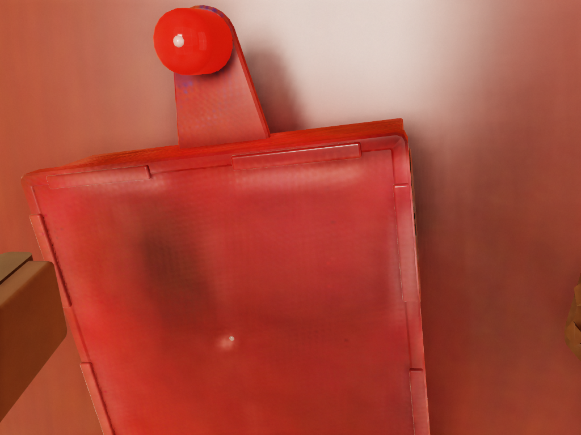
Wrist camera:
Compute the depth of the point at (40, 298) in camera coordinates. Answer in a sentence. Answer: Its depth is about 61 millimetres.
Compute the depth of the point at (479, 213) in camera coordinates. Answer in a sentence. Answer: Its depth is about 118 millimetres.
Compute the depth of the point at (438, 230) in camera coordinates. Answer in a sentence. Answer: Its depth is about 122 millimetres.
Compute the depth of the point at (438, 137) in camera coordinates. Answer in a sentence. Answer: Its depth is about 114 millimetres.
